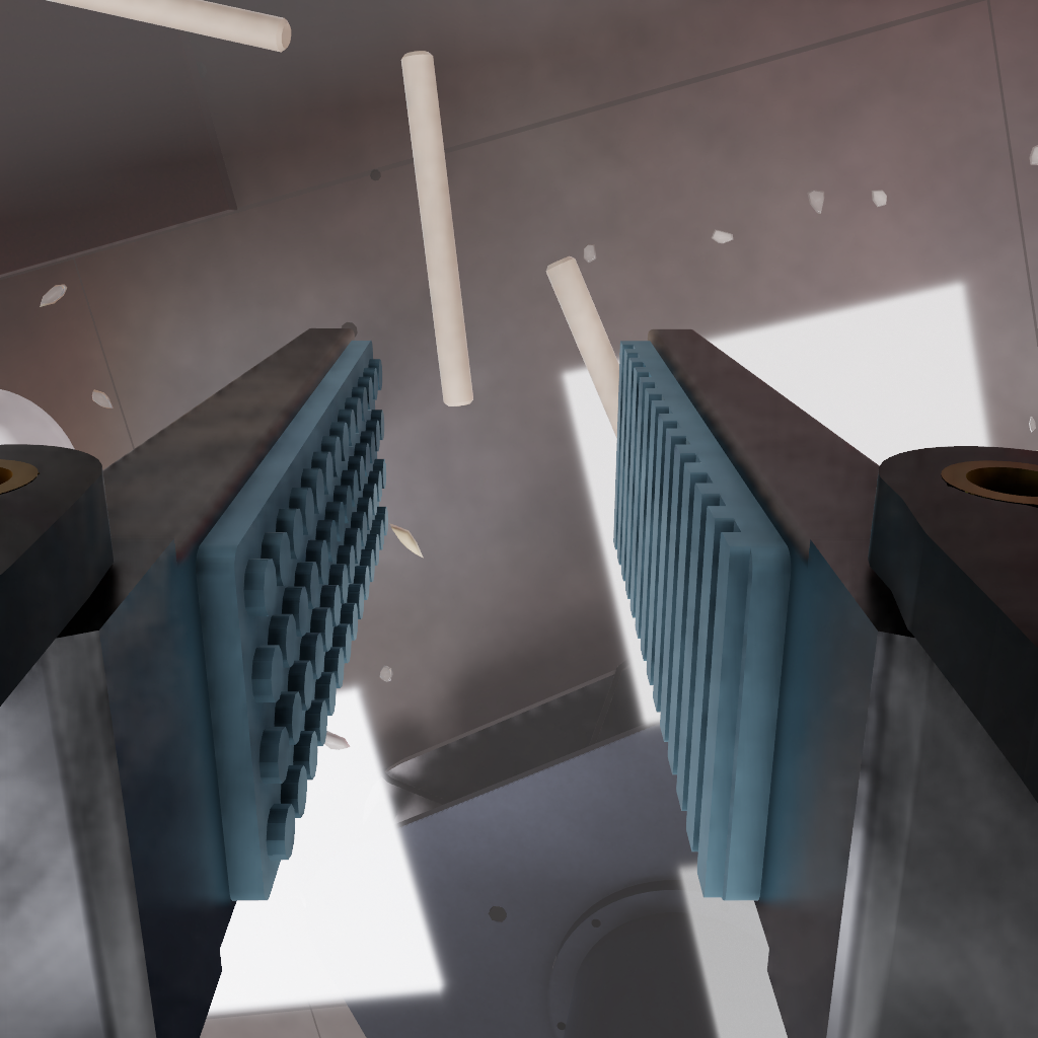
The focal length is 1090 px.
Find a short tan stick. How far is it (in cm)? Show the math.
Pixel: (432, 160)
Opposite edges: (416, 51), (458, 406)
Size in the image = √((458 − 416)² + (406 − 51)²) = 357 px
Physical size ≈ 4.6 cm
Depth = focal length × physical size ÷ size in the image = 1090 × 4.6 ÷ 357 = 14.0 cm
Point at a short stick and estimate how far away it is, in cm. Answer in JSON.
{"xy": [594, 361], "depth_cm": 14.5}
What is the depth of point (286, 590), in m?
0.067
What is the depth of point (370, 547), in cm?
10.5
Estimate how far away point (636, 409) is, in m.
0.097
